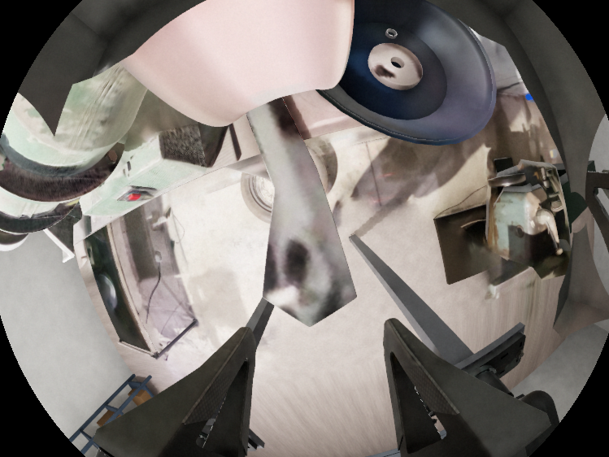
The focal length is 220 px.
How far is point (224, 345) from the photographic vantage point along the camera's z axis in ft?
0.25

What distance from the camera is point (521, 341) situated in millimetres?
173

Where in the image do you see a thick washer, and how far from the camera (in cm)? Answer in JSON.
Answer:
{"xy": [401, 82], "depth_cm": 15.3}

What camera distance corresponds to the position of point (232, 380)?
0.208ft

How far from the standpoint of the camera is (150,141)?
12.4cm

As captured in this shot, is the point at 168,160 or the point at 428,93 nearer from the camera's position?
the point at 168,160

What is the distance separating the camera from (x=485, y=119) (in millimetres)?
122

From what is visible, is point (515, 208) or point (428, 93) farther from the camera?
point (515, 208)

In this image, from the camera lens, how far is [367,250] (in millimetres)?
943

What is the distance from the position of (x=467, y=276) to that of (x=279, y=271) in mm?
1737

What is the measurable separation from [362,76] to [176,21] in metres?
0.19

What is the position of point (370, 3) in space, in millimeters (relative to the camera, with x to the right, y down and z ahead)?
(66, -228, 132)

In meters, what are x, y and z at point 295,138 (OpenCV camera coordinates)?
(-0.008, -0.074, 0.172)

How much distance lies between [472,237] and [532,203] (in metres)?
0.82

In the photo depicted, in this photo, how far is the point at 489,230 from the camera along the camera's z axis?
0.81 m

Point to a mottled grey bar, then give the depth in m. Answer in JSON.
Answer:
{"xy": [298, 210], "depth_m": 0.179}

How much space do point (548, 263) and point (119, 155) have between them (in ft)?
4.08

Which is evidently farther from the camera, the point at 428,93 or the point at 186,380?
the point at 428,93

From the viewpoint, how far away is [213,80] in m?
0.04
